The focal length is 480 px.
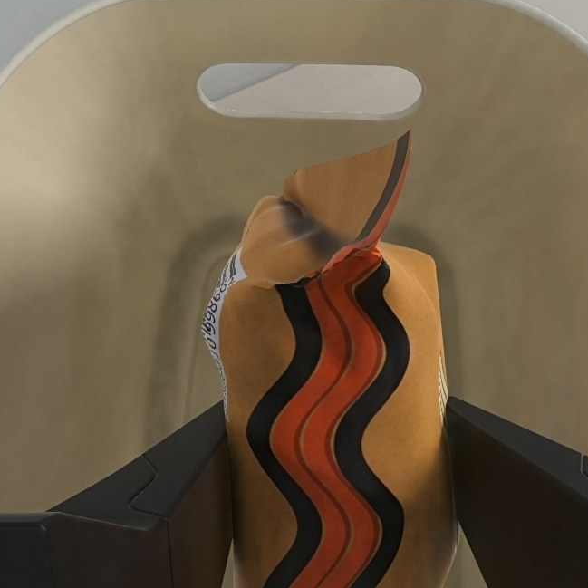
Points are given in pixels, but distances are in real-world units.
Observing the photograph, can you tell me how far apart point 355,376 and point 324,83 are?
269mm

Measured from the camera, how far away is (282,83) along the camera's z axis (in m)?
0.299

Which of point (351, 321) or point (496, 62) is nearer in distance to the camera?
point (351, 321)

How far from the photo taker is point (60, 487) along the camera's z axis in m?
0.173

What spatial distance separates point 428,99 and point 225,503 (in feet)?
0.489

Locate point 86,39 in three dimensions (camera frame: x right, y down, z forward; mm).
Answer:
(-61, -75, 145)

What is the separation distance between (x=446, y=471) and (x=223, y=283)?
0.177 feet

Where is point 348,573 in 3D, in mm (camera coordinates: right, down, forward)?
(8, 42, 72)

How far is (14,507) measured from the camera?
5.92 inches

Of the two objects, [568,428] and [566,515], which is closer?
[566,515]

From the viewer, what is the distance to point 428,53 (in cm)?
15.3

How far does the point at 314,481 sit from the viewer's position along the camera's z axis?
0.226 ft

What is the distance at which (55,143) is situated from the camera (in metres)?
0.160

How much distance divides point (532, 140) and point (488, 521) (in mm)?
127

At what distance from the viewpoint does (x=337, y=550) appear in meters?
0.071

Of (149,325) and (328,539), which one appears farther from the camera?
(149,325)

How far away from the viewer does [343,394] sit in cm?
6.8
